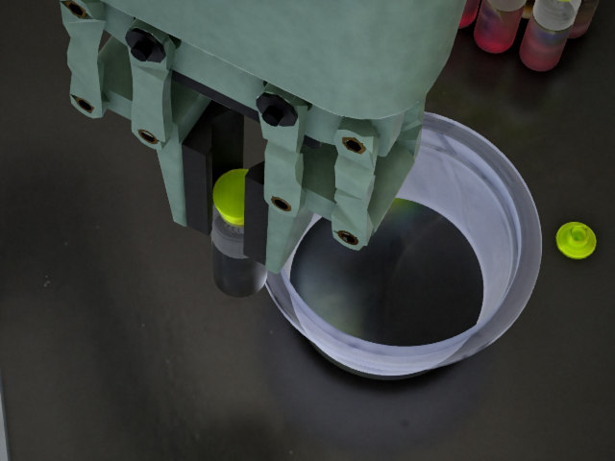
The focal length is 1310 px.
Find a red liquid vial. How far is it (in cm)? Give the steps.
Position in the image: (552, 20)
Edge pixels: (527, 25), (566, 38)
Size in pixels = √((566 - 527)² + (38 - 25)²) = 41 px
Real size ≈ 1.7 cm
Depth = focal length × real size / size in pixels = 1310 × 1.7 / 41 = 54.3 cm
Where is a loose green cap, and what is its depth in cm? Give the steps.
Position in the image: (577, 248)
Edge pixels: (562, 226), (590, 254)
Size in pixels = √((590 - 562)² + (254 - 226)²) = 40 px
Real size ≈ 1.6 cm
Depth = focal length × real size / size in pixels = 1310 × 1.6 / 40 = 52.4 cm
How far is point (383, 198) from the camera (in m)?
0.34
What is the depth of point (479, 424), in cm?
50.6
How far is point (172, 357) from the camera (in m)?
0.51
